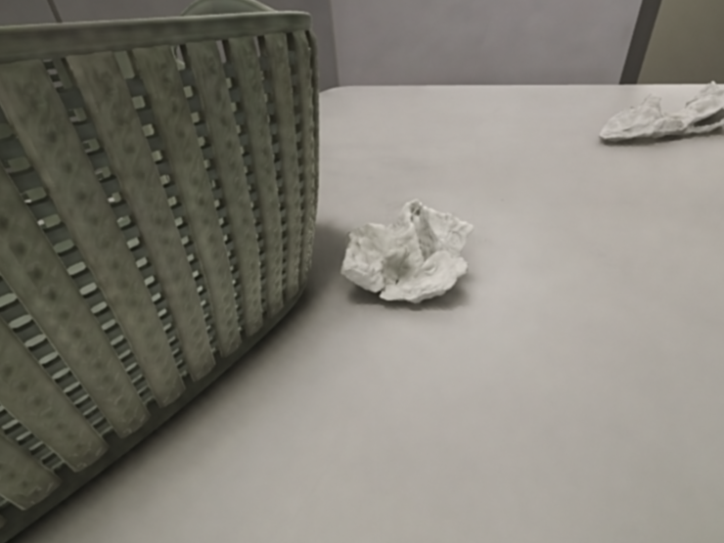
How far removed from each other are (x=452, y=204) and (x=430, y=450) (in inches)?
5.96

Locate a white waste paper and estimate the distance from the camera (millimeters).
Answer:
(424, 229), 157 millimeters

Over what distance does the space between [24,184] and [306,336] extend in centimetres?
9.0

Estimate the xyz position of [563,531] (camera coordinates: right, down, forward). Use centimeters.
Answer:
(4.3, 5.5, 8.0)

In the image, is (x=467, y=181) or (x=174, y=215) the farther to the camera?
(x=467, y=181)

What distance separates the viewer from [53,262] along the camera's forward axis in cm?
6.8

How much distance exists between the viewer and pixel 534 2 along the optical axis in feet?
1.553

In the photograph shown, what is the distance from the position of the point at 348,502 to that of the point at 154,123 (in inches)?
3.66

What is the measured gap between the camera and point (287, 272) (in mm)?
133

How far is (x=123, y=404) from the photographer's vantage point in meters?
0.093

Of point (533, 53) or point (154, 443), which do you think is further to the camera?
point (533, 53)

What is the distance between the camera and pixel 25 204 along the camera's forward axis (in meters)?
0.063

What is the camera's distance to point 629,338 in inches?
4.86

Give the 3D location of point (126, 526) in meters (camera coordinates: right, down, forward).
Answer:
(-0.054, 0.059, 0.087)

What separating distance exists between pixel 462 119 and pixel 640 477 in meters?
0.359

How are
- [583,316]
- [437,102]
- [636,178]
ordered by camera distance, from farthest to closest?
[437,102]
[636,178]
[583,316]

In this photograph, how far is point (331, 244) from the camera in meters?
0.190

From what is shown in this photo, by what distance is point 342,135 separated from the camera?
0.365 meters
